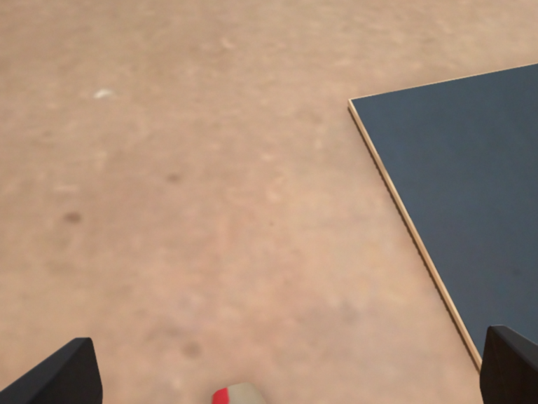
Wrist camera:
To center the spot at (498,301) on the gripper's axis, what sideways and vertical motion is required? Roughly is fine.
Move 8 centimetres to the right and 6 centimetres down.
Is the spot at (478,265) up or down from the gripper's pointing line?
Go down.
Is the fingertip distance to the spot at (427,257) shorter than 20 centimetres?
Yes
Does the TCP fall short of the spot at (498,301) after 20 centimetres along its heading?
No
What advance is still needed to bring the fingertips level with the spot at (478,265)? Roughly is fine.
10 centimetres more.
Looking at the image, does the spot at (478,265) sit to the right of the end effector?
Yes
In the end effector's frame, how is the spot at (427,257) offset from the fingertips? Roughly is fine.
In the end effector's own frame, reaching the spot at (427,257) takes a move of 5 centimetres to the right, 5 centimetres down and 11 centimetres forward.
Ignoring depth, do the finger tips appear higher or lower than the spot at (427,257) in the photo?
The finger tips are lower in the photo.
